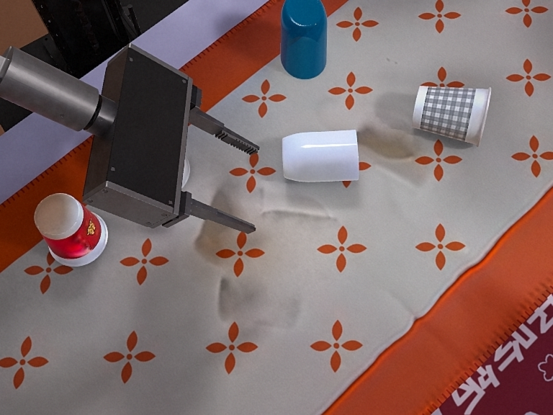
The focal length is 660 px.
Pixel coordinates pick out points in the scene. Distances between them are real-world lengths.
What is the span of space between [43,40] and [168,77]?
90.7cm

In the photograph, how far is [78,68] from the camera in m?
1.356

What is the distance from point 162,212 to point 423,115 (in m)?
0.378

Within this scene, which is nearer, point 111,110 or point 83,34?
point 111,110

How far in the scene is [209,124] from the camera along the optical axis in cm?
70.2

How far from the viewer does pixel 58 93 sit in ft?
1.844

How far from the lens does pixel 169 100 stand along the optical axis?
2.127 feet

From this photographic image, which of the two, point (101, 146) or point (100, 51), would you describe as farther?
point (100, 51)

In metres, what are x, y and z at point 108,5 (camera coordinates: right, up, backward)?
(-0.325, 0.390, -1.267)

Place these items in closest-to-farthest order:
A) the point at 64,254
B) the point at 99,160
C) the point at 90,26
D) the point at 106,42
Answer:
the point at 99,160
the point at 64,254
the point at 90,26
the point at 106,42

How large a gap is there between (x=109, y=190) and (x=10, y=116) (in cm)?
92.9

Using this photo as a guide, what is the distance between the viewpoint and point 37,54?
1441 millimetres

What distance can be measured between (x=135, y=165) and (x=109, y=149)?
2.6cm

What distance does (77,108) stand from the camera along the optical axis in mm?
574

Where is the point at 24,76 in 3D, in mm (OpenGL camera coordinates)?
(-209, 109, -544)

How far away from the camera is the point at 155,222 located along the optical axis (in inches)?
24.49

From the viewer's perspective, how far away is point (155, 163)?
60.9 cm
